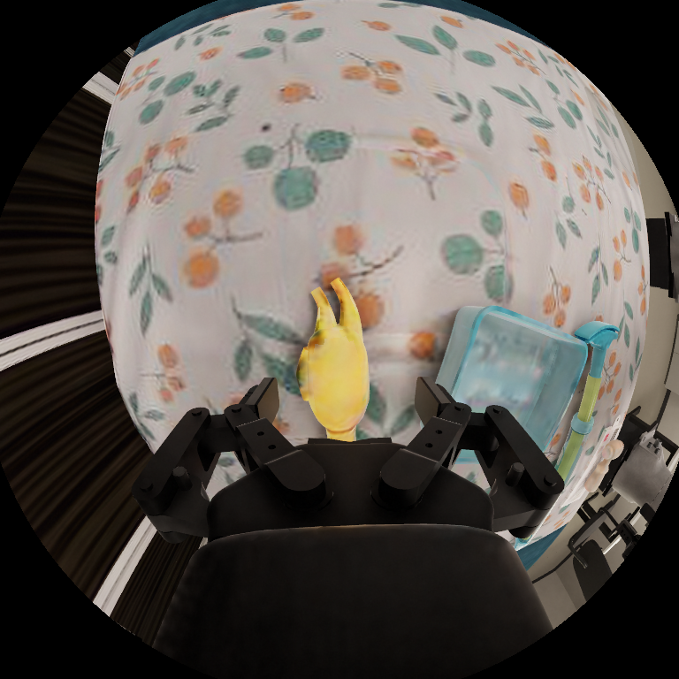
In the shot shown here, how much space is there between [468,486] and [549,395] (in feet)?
0.644

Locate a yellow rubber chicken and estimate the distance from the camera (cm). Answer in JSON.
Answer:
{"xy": [343, 385], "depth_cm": 14.3}

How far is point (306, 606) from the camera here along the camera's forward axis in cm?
1.5

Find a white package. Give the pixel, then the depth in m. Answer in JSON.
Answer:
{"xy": [574, 495], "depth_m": 0.243}

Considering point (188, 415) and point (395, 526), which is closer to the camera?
point (395, 526)

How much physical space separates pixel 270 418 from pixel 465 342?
0.408 ft

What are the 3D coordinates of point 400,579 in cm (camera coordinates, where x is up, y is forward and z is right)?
(-2.7, 1.8, 0.7)

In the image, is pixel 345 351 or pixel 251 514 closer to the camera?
pixel 251 514

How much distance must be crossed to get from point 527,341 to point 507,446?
14.7 cm

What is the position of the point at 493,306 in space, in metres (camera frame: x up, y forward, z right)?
(0.020, 0.127, 0.092)

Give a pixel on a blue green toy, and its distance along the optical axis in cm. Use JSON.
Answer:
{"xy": [573, 438], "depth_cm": 18.6}

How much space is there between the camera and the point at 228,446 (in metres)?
0.099

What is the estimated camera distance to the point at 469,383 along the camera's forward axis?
0.181 meters

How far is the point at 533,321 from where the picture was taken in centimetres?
12.9

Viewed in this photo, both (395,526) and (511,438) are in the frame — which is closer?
(395,526)

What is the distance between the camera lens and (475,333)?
132 mm

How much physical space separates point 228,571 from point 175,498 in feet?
0.185

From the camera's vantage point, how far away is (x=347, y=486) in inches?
2.47

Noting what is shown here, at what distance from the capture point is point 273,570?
0.78 inches

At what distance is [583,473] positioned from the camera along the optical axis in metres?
0.227
